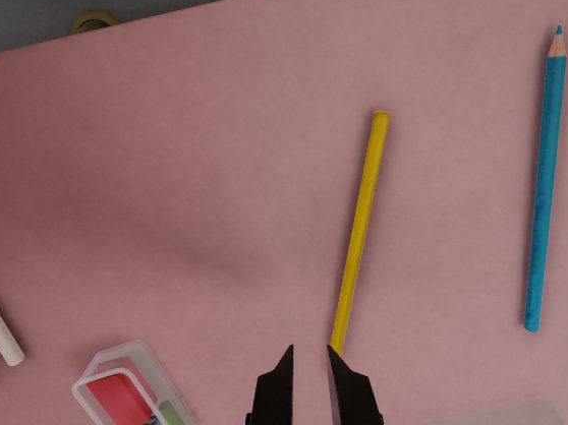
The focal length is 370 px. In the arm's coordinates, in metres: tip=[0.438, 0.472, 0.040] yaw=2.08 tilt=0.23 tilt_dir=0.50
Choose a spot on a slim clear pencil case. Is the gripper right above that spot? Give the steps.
Slim clear pencil case: pixel (156, 386)
Where the gripper would land: (307, 288)
Gap right in the image ≈ -0.090 m
Gap up in the image ≈ -0.060 m
Image right, in the arm's axes = (cos(yaw), sin(yaw)) = (cos(2.08), sin(2.08)) = (-0.487, 0.873)
Image up, in the arm's axes = (-sin(yaw), cos(yaw)) = (-0.873, -0.487)
Move = gap right · image right + gap up · image up = -0.090 · (-0.487, 0.873) + (-0.060) · (-0.873, -0.487) = (0.096, -0.049) m
Target = tip + move = (0.438, 0.472) + (0.096, -0.049) = (0.534, 0.423) m
Length of the move = √(0.096² + (-0.049)²) = 0.108 m
Lined up (within 0.02 m)? 0.108 ≥ 0.02, so no
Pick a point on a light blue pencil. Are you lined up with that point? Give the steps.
Light blue pencil: pixel (547, 163)
Where the gripper would land: (307, 288)
Gap right in the image ≈ 0.116 m
Gap up in the image ≈ 0.076 m
Image right, in the arm's axes = (cos(yaw), sin(yaw)) = (cos(2.08), sin(2.08)) = (-0.487, 0.873)
Image up, in the arm's axes = (-sin(yaw), cos(yaw)) = (-0.873, -0.487)
Move = gap right · image right + gap up · image up = 0.116 · (-0.487, 0.873) + 0.076 · (-0.873, -0.487) = (-0.123, 0.064) m
Target = tip + move = (0.438, 0.472) + (-0.123, 0.064) = (0.315, 0.536) m
Length of the move = √((-0.123)² + 0.064²) = 0.139 m
Lined up (within 0.02 m)? 0.139 ≥ 0.02, so no
